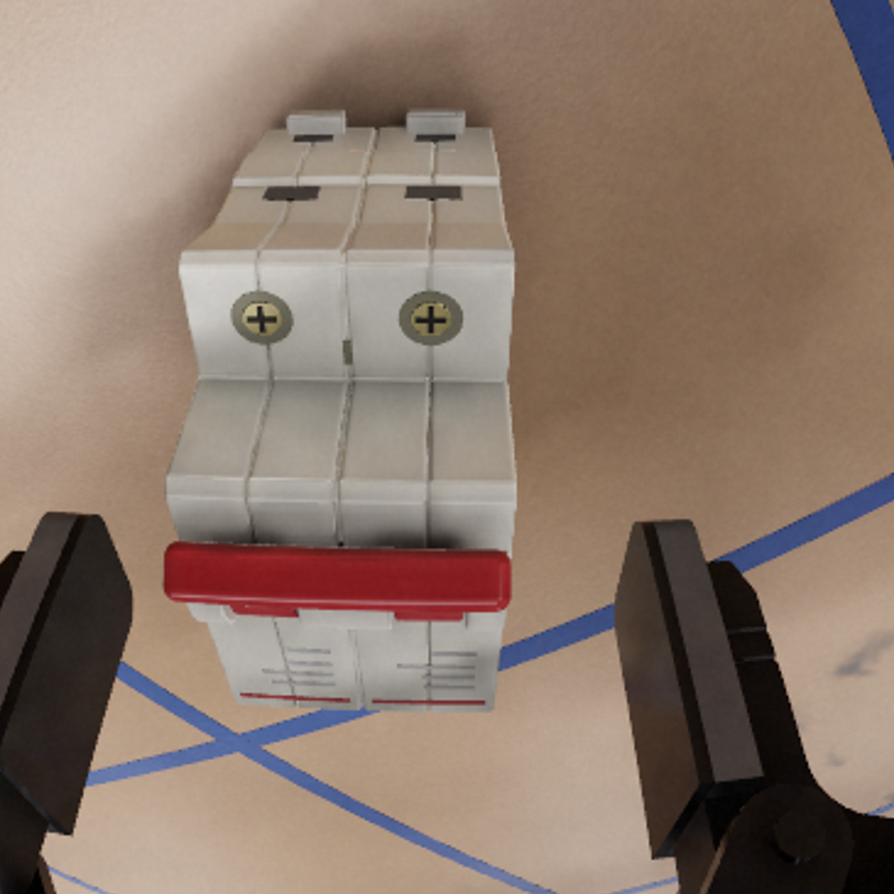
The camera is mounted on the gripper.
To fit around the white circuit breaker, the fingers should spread 3.5 centimeters.
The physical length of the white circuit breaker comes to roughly 8.2 centimeters.
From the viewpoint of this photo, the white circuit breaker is 8.8 centimeters away.
